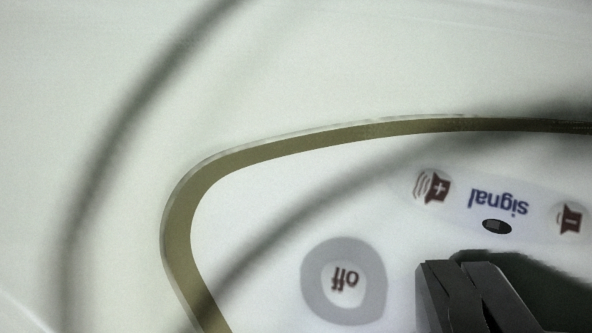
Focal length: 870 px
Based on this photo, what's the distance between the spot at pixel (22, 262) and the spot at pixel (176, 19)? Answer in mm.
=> 65 mm
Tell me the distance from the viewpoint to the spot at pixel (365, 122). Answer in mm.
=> 192 mm
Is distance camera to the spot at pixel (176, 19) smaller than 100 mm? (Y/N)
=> N
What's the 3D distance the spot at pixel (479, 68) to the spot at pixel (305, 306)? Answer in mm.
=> 66 mm
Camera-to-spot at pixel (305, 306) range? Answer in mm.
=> 179 mm
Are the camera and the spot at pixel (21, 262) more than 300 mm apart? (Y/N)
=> N
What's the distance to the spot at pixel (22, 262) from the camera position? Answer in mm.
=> 182 mm
